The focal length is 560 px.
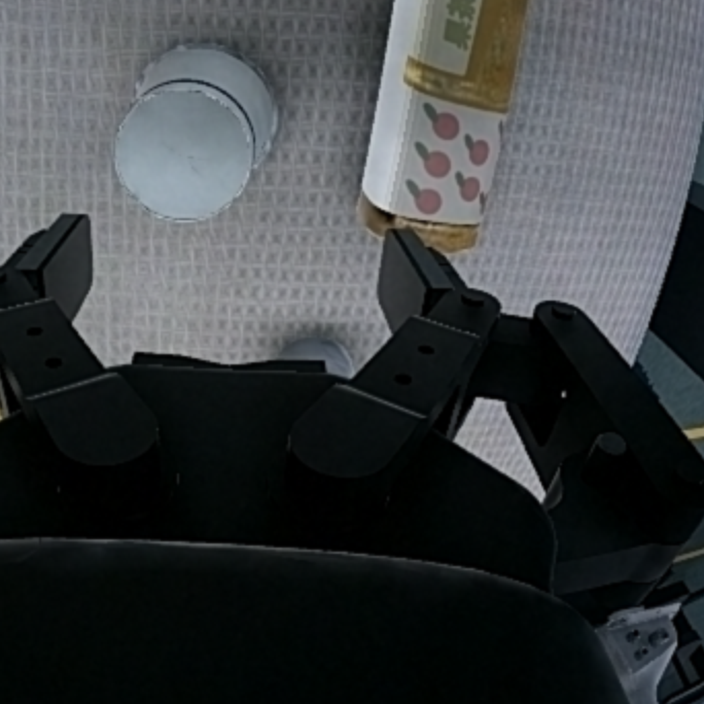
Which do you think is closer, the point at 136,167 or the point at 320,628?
the point at 320,628

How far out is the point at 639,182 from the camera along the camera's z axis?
0.317 metres

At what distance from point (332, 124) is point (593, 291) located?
210mm

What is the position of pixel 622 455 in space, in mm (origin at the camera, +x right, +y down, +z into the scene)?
(40, 18, 78)

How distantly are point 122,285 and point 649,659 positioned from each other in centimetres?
76.6

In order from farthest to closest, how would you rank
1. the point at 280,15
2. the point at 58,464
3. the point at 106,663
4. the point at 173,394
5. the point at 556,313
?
the point at 280,15, the point at 556,313, the point at 173,394, the point at 58,464, the point at 106,663

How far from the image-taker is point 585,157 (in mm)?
301

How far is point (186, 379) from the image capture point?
0.268ft

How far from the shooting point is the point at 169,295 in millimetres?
304

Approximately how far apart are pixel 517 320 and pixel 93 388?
0.282ft

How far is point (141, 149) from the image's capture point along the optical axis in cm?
18.0

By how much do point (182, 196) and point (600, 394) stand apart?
0.525 ft

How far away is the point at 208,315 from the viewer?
0.316m

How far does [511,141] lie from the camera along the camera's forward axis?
0.940 feet

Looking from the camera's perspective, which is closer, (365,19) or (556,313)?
(556,313)

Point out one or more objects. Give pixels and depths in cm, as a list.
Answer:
- amber drink bottle (449,9): 19.1 cm
- white cup (210,136): 18.2 cm

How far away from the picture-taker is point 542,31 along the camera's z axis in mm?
255

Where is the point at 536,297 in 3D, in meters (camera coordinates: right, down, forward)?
(0.118, -0.030, 0.349)
